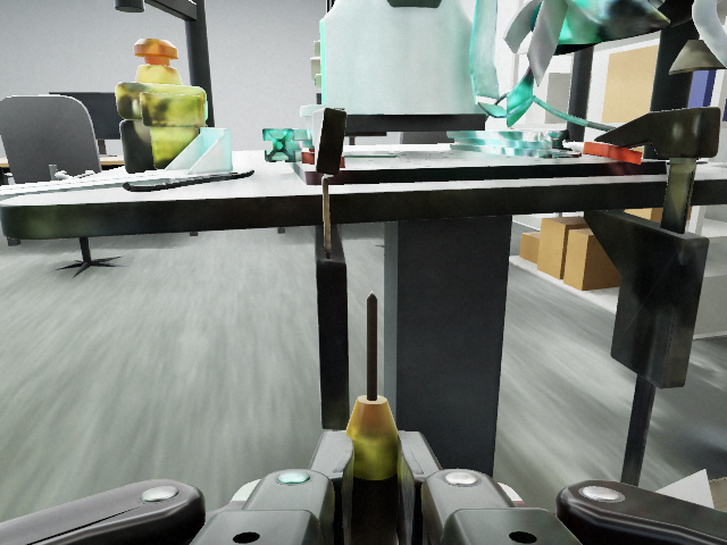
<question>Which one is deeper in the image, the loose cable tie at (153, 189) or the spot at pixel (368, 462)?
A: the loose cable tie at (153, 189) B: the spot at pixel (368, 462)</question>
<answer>A</answer>
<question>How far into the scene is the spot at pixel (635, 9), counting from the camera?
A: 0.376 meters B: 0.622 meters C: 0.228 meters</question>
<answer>A</answer>
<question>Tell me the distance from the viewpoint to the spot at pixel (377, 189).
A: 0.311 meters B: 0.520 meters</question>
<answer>A</answer>
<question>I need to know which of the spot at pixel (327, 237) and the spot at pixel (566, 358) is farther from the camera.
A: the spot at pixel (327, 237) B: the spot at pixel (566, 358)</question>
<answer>B</answer>
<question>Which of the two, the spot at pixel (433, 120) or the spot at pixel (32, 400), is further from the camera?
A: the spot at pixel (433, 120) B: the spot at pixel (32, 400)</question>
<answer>B</answer>
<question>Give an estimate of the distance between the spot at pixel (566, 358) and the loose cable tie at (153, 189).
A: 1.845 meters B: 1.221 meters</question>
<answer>A</answer>
